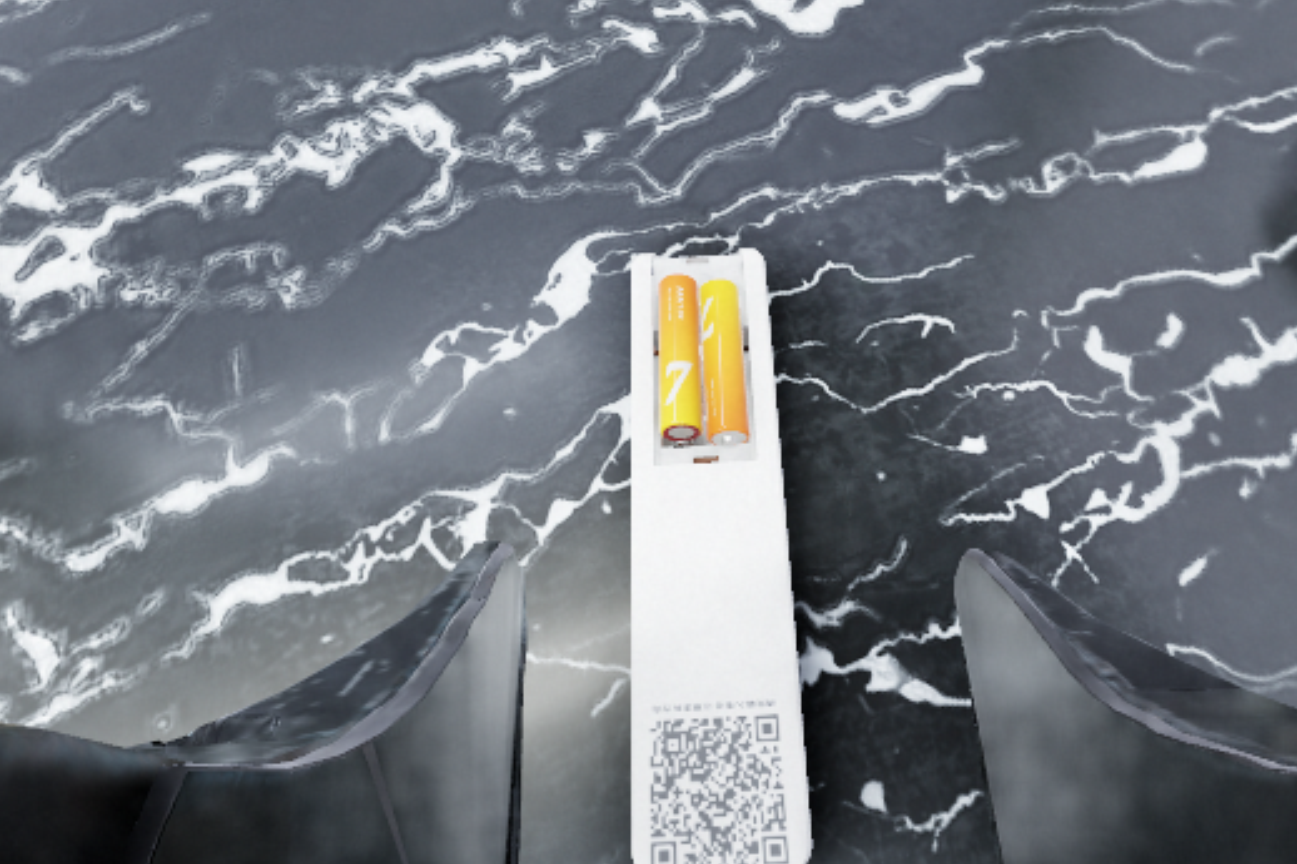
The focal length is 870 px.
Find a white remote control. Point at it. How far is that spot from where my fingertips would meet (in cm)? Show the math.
Where the fingertips would meet: pixel (742, 536), depth: about 14.2 cm
White remote control: pixel (729, 800), depth: about 17.1 cm
Forward = object depth - fingertip depth = 17.1 - 14.2 = 2.9 cm
Right of the fingertips: about -0.2 cm
Down from the fingertips: about 5.5 cm
Distance = sqrt(forward^2 + right^2 + down^2) = sqrt(2.9^2 + (-0.2)^2 + 5.5^2) = 6.2 cm
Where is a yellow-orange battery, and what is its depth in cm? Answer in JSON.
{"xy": [722, 366], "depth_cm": 20.9}
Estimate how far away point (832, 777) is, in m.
0.192
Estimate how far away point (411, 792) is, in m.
0.079
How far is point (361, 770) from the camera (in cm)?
6.8
